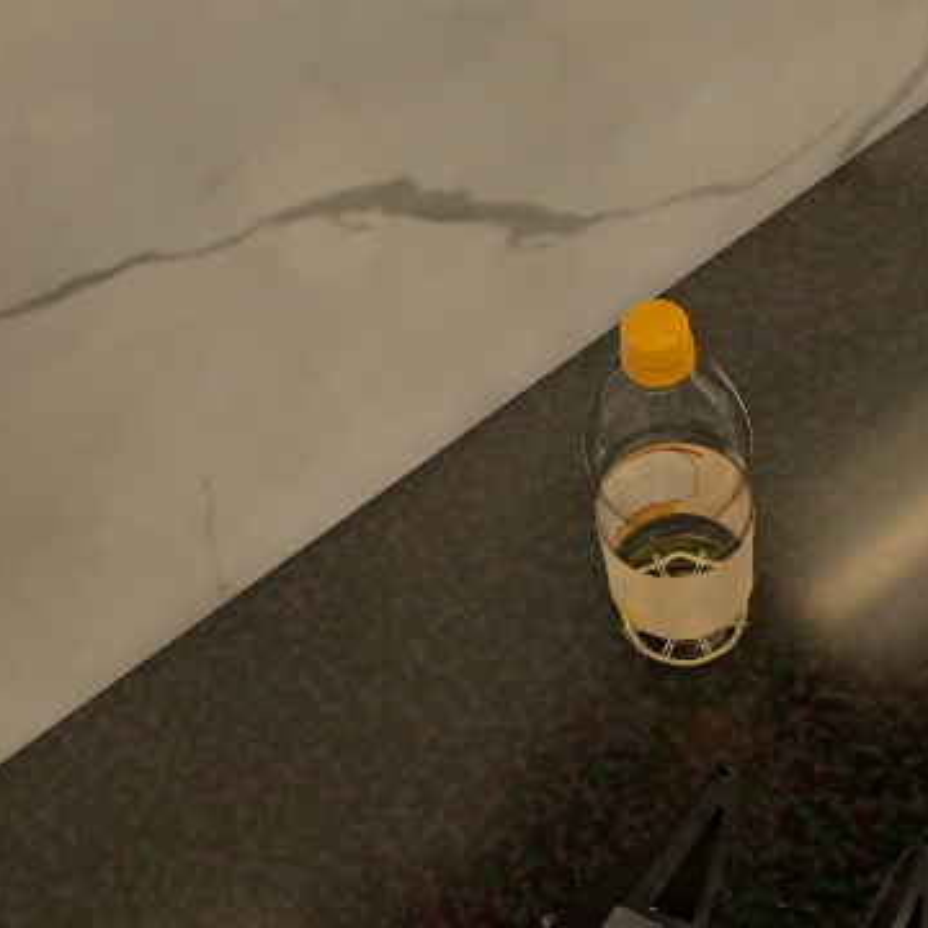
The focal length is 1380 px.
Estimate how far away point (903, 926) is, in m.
0.442
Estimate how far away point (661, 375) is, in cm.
59.1
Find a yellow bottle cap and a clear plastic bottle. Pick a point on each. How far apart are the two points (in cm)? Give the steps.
Yellow bottle cap: at (643, 333), depth ~ 58.7 cm
Clear plastic bottle: at (674, 599), depth ~ 71.8 cm
Gap across the image ~ 13.1 cm
Depth gap = 71.8 - 58.7 = 13.1 cm
Distance = sqrt(gap across the image**2 + depth gap**2) = sqrt(13.1**2 + 13.1**2) = 18.5 cm
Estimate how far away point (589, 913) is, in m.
0.482
